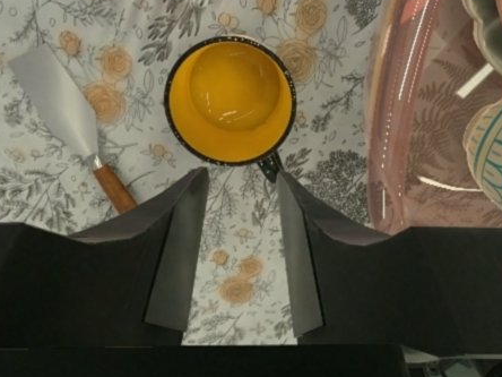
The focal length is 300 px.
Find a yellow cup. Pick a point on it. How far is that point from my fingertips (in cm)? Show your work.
Where the fingertips would meet: at (241, 165), depth ~ 14.2 cm
Yellow cup: at (236, 119), depth ~ 28.6 cm
Ahead = object depth - fingertip depth = 28.6 - 14.2 = 14.4 cm
Right of the fingertips ~ -1.3 cm
Down from the fingertips ~ -3.8 cm
Distance = sqrt(ahead**2 + right**2 + down**2) = sqrt(14.4**2 + (-1.3)**2 + (-3.8)**2) = 14.9 cm
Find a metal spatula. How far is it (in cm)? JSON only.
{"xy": [54, 97], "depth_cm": 27.9}
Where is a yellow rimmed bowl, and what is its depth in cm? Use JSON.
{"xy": [493, 160], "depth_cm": 23.6}
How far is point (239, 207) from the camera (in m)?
0.335
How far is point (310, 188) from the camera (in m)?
0.328
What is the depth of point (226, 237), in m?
0.350
